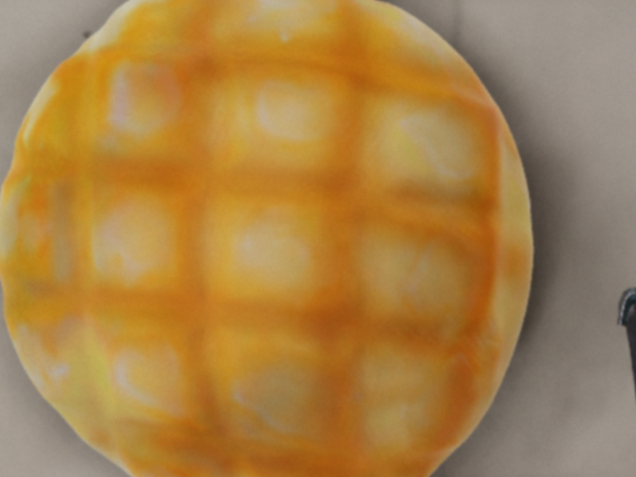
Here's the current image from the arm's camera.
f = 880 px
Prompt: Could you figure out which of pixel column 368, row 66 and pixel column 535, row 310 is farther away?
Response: Pixel column 535, row 310.

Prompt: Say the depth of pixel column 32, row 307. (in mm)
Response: 146 millimetres.

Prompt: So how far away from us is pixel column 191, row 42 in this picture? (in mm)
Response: 144 millimetres.

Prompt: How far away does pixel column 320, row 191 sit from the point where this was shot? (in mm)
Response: 138 millimetres.

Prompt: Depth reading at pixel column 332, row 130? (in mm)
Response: 138 millimetres.

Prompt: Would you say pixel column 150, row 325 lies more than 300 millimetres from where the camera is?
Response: No.

